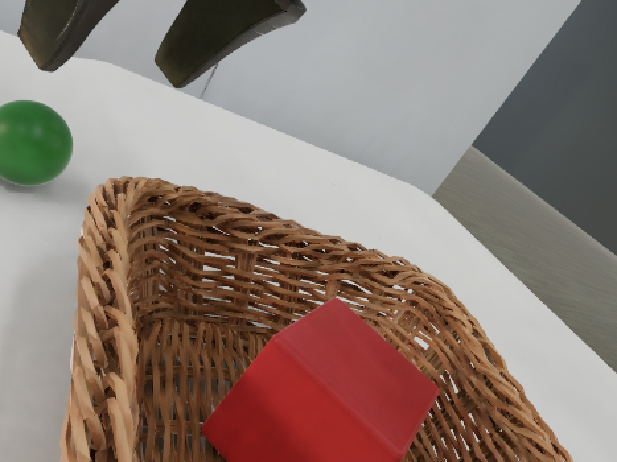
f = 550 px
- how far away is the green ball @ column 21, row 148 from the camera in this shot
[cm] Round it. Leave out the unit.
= 25
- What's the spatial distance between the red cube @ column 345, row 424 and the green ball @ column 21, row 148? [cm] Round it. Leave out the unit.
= 20
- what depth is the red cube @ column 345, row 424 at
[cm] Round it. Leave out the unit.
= 16
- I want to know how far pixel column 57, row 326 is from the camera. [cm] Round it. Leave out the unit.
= 22
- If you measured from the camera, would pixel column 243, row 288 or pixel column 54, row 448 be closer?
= pixel column 54, row 448
